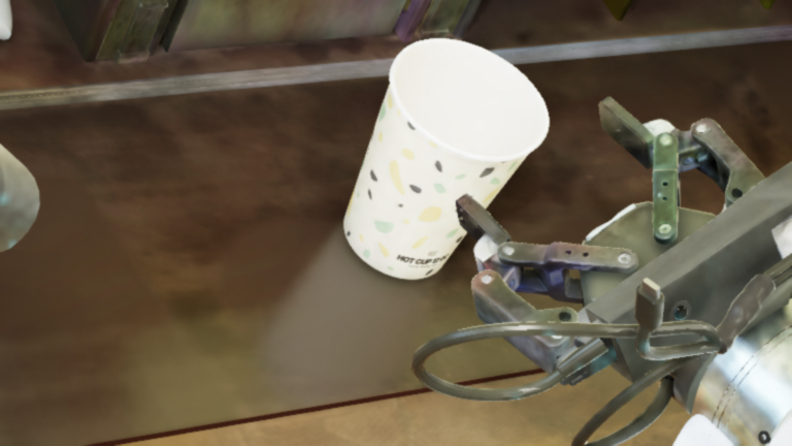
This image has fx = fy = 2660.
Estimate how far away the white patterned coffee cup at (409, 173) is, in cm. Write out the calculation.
Actual span ≈ 13.0 cm
Edge pixels: (351, 246), (502, 58)
Apparent span = √((502 - 351)² + (246 - 58)²) = 241 px
Distance from the camera = focal length · actual span / apparent span = 2660 · 13.0 / 241 = 143.5 cm
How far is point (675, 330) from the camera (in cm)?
111.8
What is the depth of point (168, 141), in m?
1.445
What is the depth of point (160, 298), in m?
1.364
